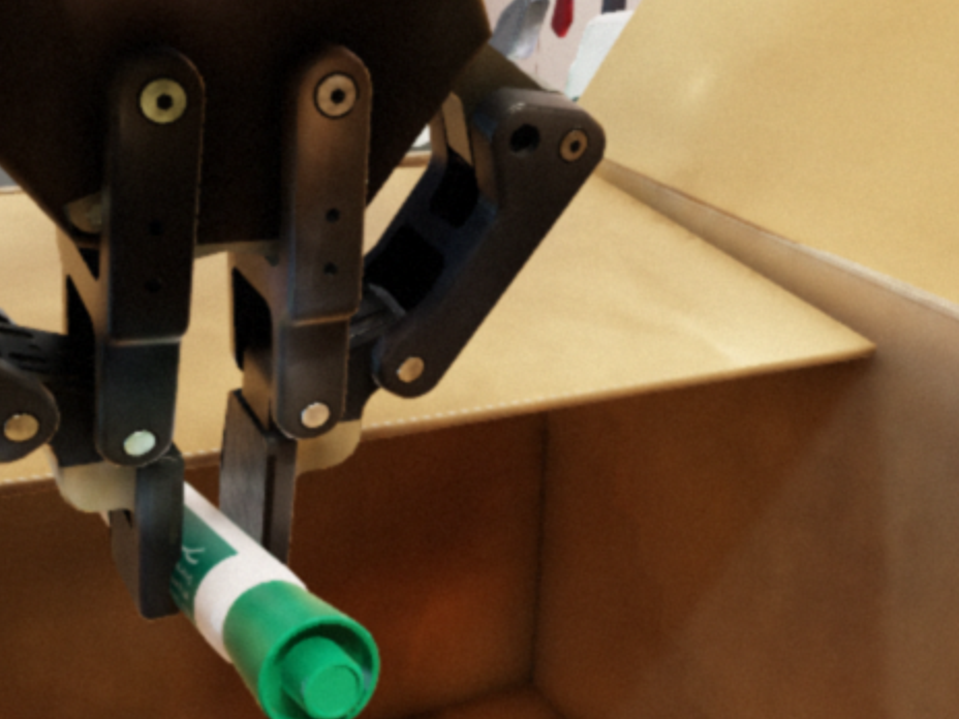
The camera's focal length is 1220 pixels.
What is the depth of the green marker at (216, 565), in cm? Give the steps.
Physical size ≈ 1.7 cm
Endpoints: (177, 605), (246, 535)
Apparent size = √((246 - 177)² + (605 - 535)²) = 98 px
Distance = focal length × physical size / apparent size = 1220 × 1.7 / 98 = 21.2 cm
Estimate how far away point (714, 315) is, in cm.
35.3
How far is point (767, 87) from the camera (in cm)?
39.9
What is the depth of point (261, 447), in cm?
21.5
